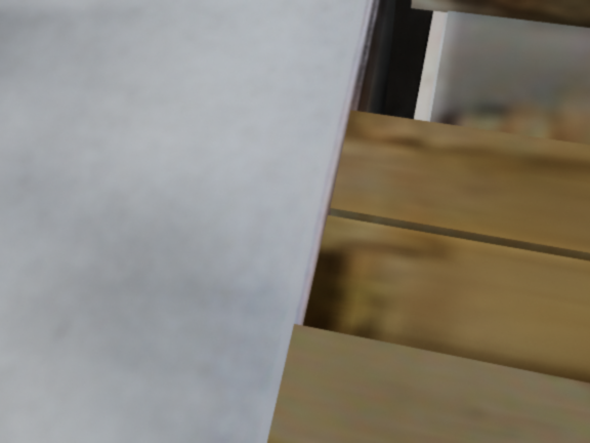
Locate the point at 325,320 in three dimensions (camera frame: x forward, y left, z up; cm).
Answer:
(14.3, -0.7, -2.4)

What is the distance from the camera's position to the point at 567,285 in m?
0.140

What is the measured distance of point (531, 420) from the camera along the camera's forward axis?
124 millimetres

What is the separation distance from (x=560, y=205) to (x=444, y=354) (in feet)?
0.167

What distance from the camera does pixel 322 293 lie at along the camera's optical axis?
146mm

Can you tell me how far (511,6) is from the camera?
19.8 cm

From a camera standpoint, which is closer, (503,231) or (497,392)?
(497,392)

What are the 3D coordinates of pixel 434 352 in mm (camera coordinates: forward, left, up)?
(132, -31, -29)

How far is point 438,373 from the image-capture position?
13.0cm

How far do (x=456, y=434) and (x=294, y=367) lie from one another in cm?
3.7

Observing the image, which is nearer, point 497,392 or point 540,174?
point 497,392

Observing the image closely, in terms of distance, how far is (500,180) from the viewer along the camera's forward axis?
0.500 ft

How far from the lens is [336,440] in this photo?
0.416ft

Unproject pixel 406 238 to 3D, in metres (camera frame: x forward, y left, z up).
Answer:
(0.149, -0.028, -0.004)

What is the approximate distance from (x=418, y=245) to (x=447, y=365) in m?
0.031

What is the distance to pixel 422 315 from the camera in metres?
0.141

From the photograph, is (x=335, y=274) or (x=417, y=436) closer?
(x=417, y=436)

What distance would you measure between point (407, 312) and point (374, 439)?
0.102 ft

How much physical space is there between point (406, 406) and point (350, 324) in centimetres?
2.4

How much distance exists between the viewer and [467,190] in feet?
0.500
